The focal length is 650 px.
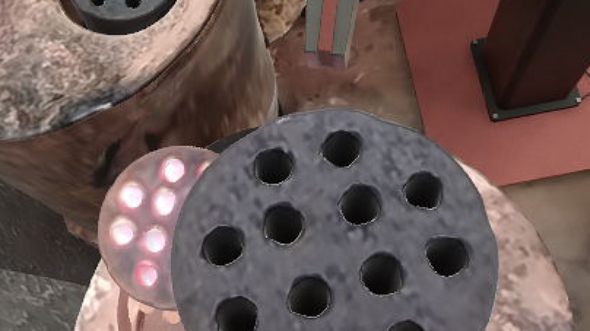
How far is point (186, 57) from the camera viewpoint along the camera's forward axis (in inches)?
21.18

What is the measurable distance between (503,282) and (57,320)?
57.5cm

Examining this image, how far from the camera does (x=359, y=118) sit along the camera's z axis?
0.700ft

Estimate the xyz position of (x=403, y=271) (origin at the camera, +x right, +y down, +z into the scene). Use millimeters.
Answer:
(33, 32, 191)

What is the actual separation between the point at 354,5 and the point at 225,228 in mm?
92

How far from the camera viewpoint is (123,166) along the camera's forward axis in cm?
62.7

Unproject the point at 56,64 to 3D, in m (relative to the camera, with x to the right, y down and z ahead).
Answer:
(-0.191, -0.080, 0.536)

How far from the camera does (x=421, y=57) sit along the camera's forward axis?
4.679ft

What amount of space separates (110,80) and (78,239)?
2.258ft

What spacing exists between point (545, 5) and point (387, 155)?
91.7 cm

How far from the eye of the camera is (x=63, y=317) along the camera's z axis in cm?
81.9

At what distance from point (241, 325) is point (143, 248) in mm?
181

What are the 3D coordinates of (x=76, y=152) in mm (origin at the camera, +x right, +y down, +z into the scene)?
(-187, -10, 567)

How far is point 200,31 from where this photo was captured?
20.94 inches

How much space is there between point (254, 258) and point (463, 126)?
1231 millimetres

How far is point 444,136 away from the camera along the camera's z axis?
136.0 centimetres

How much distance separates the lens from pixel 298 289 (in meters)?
0.196

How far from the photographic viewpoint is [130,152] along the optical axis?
0.608 meters
